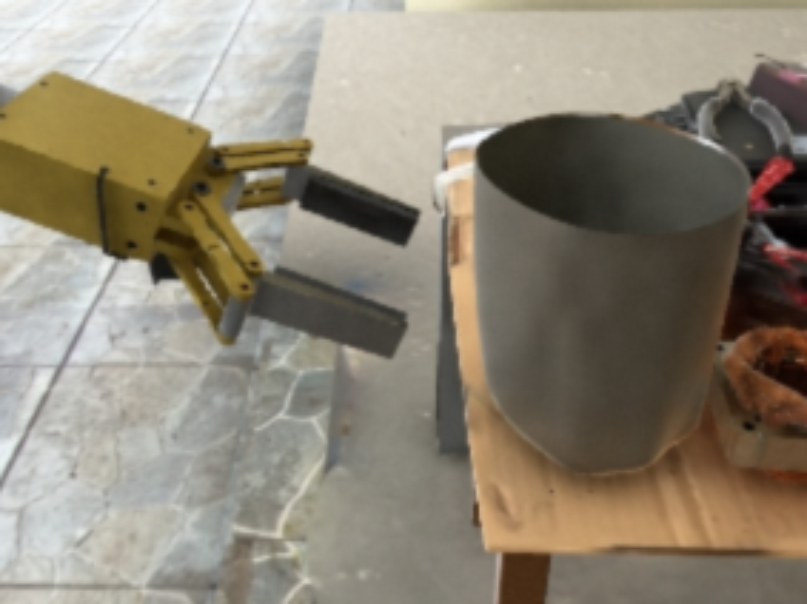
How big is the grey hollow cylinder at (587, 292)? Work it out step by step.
Physical size ≈ 18.9 cm
Opposite edges: (554, 461), (624, 114)
Size in pixels = sqrt((624 - 554)^2 + (461 - 114)^2) = 354 px
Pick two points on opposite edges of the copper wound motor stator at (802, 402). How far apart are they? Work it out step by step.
Physical size ≈ 8.0 cm
Opposite edges: (800, 331), (806, 481)
Size in pixels = sqrt((806 - 800)^2 + (481 - 331)^2) = 150 px
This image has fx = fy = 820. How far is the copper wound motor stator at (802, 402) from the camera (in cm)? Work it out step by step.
Distance from the camera = focal length * physical size / size in pixels = 820 * 8.0 / 150 = 43.7 cm
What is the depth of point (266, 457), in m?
1.06
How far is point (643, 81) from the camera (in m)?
2.17
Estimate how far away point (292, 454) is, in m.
1.06
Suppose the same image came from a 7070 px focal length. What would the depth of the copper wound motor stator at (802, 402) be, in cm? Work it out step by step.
Distance from the camera = focal length * physical size / size in pixels = 7070 * 8.0 / 150 = 377.1 cm
